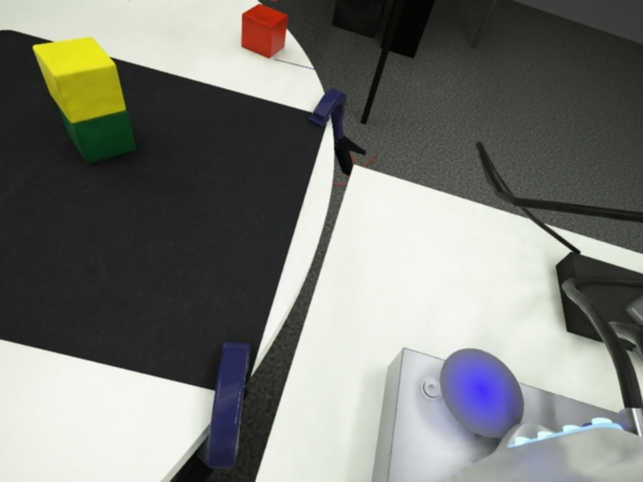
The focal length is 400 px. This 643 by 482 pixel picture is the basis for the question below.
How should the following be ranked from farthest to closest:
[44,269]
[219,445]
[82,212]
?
1. [82,212]
2. [44,269]
3. [219,445]

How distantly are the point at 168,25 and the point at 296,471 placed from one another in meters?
0.62

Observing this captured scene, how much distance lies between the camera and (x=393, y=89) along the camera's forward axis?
211.4cm

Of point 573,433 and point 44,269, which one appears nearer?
point 573,433

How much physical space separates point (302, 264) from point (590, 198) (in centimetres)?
194.0

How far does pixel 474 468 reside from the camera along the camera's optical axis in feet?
0.76

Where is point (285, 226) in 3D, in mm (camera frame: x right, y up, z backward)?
(-35, 15, -408)

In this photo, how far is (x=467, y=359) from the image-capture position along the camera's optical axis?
0.28 m

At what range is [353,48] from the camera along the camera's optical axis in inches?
91.09

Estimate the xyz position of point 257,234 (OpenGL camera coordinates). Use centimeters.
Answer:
(-6.2, 0.6, -39.5)

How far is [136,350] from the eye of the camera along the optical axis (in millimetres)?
308

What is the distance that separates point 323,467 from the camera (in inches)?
11.08

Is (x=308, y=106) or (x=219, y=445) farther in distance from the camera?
(x=308, y=106)

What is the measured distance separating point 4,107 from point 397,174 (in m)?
1.43

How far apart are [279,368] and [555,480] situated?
99.2 centimetres

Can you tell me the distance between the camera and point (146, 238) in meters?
0.37

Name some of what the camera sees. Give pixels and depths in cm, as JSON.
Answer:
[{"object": "red cube", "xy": [268, 31], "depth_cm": 57.1}, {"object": "green cube", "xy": [114, 134], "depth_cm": 40.5}, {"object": "blue clamp", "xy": [343, 144], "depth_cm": 60.1}]

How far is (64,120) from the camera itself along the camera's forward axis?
15.95 inches
